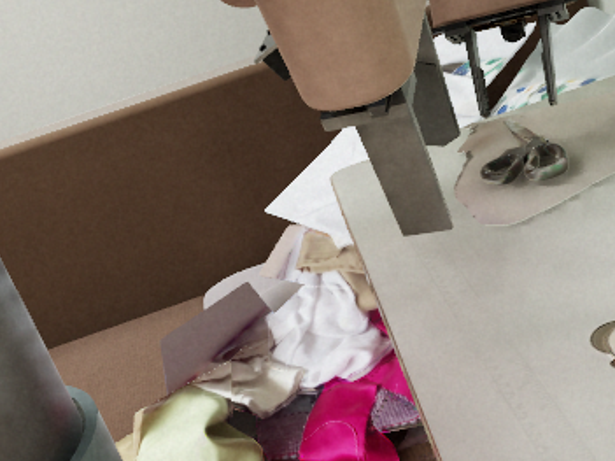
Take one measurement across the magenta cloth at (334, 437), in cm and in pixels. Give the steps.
True size ≈ 10.9 cm
Opposite edges: (299, 444), (378, 430)
Size in pixels = √((378 − 299)² + (444 − 430)²) = 80 px
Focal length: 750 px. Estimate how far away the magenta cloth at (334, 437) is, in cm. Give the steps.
Depth = focal length × true size / size in pixels = 750 × 10.9 / 80 = 102.2 cm
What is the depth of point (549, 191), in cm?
66.6
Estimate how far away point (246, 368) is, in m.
1.156
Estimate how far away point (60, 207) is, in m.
1.665
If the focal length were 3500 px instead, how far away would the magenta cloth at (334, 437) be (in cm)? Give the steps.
Depth = focal length × true size / size in pixels = 3500 × 10.9 / 80 = 476.9 cm
